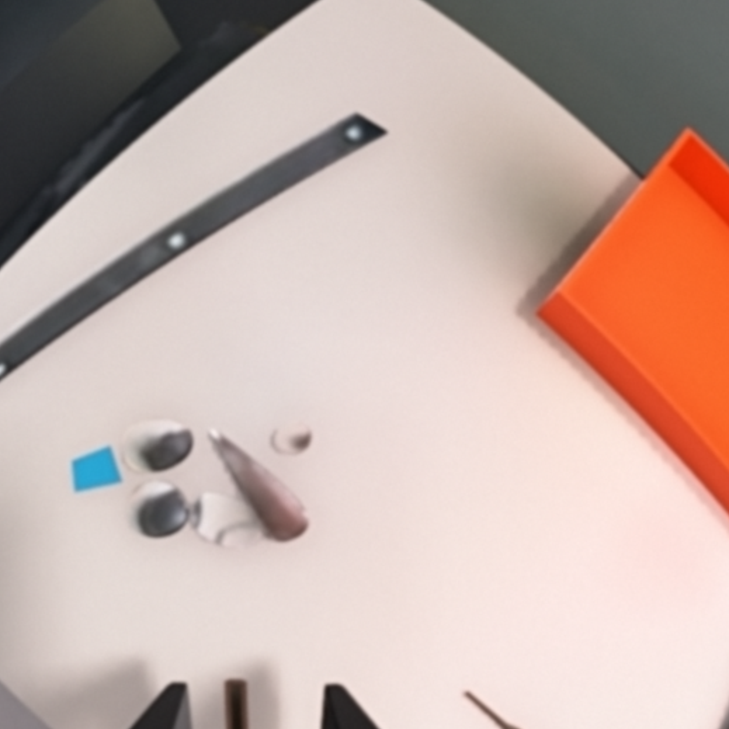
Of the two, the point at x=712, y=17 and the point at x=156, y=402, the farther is the point at x=712, y=17.
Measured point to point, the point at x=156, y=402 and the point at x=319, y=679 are 67 millimetres apart.
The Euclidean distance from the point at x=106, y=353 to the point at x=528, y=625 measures 109 millimetres.
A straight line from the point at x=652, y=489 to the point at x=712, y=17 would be 270 millimetres long.
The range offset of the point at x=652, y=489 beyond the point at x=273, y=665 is 24 millimetres.
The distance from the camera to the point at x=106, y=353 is 134 millimetres.
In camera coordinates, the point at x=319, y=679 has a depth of 126 millimetres.
